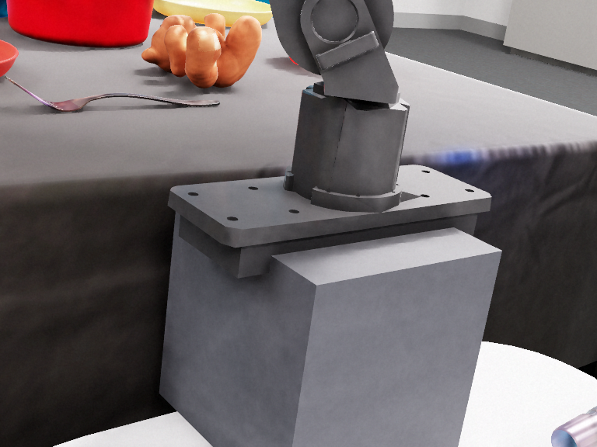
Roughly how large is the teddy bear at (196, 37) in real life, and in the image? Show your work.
Actual span: about 9.6 cm
Edges: (163, 21), (250, 64)
Span in pixels = sqrt((250 - 163)^2 + (64 - 21)^2) = 97 px
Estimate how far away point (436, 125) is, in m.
0.822
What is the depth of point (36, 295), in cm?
54.5
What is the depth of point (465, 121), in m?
0.854
